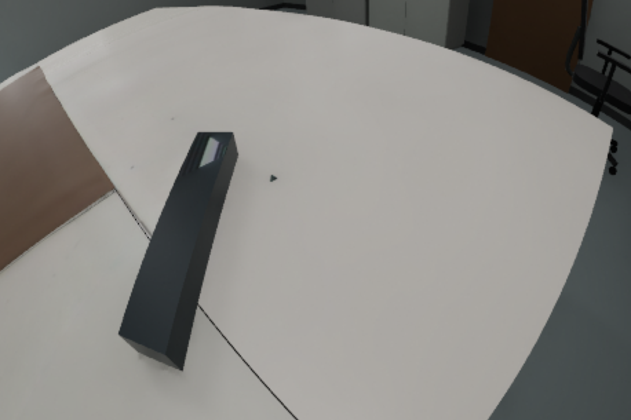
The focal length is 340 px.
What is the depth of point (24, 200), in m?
0.433
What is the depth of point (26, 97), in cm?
85.4
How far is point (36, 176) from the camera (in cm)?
47.1
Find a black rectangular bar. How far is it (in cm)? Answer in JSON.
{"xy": [170, 322], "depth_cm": 24.7}
